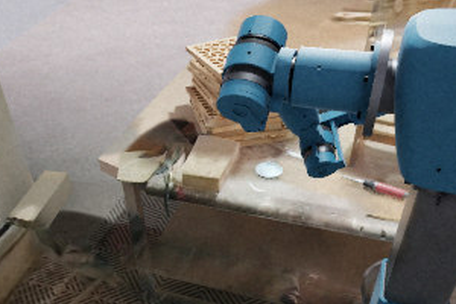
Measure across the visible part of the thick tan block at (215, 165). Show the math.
Real size ≈ 14.6 cm
Opposite edges: (190, 153), (229, 173)
Size in the image = √((229 − 190)² + (173 − 153)²) = 44 px
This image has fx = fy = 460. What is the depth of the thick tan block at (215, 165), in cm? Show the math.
Depth = focal length × real size / size in the image = 460 × 14.6 / 44 = 152.6 cm
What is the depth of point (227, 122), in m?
1.599
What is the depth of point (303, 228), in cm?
211.9
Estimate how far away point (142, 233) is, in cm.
186.0
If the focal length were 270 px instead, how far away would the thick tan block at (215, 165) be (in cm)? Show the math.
Depth = focal length × real size / size in the image = 270 × 14.6 / 44 = 89.6 cm
